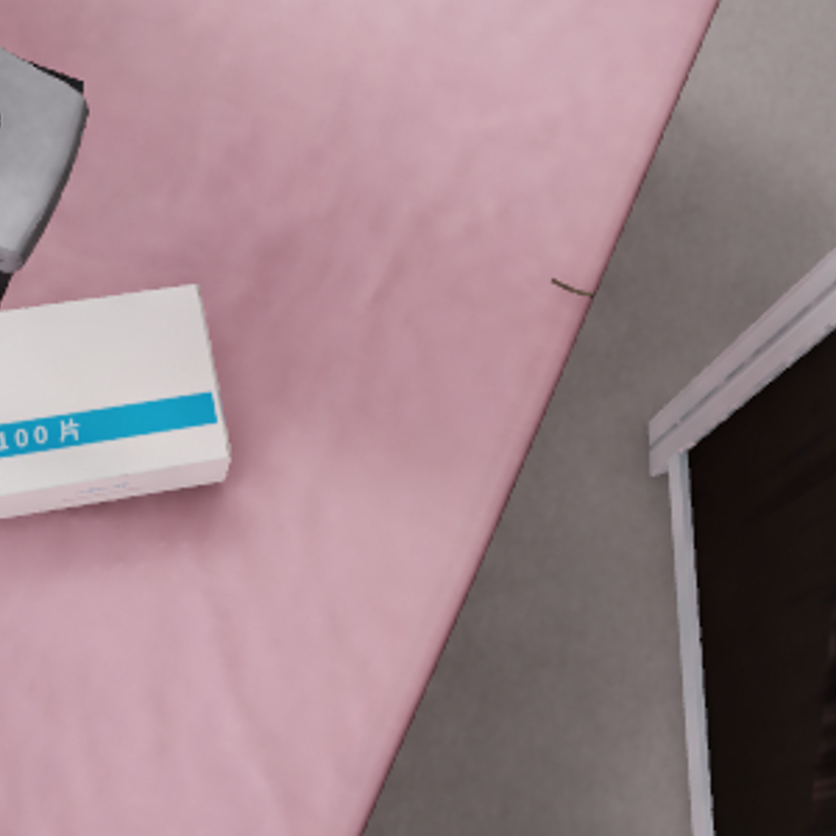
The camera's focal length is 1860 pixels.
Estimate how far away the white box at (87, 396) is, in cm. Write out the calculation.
Real span ≈ 10.2 cm
Opposite edges: (72, 300), (105, 500)
Span in pixels = √((105 - 72)² + (500 - 300)²) = 203 px
Distance from the camera = focal length × real span / span in pixels = 1860 × 10.2 / 203 = 93.5 cm
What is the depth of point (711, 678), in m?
1.582
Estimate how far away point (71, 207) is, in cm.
99.6
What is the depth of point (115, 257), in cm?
98.9
